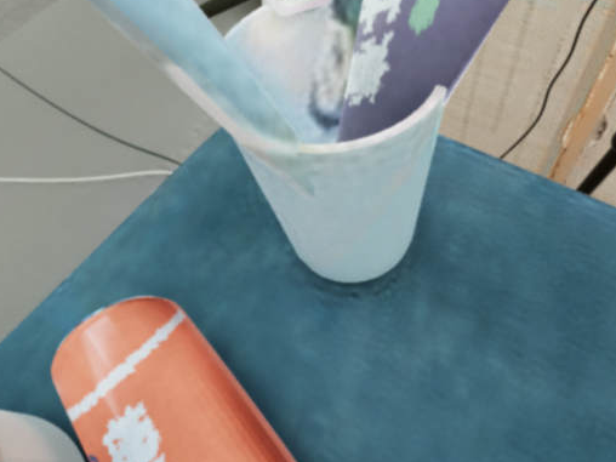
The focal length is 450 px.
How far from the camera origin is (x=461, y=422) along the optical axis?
181 mm

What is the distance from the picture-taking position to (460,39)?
12.0 centimetres

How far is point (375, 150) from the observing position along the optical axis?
13.0 centimetres

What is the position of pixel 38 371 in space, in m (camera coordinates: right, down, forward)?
(-0.129, 0.068, 0.226)

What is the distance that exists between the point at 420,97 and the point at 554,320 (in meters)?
0.13

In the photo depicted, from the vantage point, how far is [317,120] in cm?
21.2

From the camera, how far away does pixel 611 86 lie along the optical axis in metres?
0.71

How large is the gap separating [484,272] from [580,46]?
0.68 m

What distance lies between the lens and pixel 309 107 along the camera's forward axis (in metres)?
0.20

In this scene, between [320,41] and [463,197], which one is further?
[463,197]

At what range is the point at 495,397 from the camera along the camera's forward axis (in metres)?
0.18

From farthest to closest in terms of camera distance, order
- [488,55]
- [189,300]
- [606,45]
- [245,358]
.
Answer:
1. [488,55]
2. [606,45]
3. [189,300]
4. [245,358]

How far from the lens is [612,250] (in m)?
0.21

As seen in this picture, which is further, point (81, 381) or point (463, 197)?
point (463, 197)

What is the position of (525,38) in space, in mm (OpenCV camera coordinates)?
(369, -325, 754)

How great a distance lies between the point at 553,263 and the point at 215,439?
6.72 inches

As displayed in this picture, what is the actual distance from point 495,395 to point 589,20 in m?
0.72

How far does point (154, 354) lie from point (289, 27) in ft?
0.43

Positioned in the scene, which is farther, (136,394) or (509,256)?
(509,256)

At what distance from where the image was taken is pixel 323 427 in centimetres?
19.0

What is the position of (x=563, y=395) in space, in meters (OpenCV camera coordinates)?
(0.108, 0.069, 0.179)

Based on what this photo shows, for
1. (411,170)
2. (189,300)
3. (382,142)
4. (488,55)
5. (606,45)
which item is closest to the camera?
(382,142)

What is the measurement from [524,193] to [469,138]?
0.81 meters
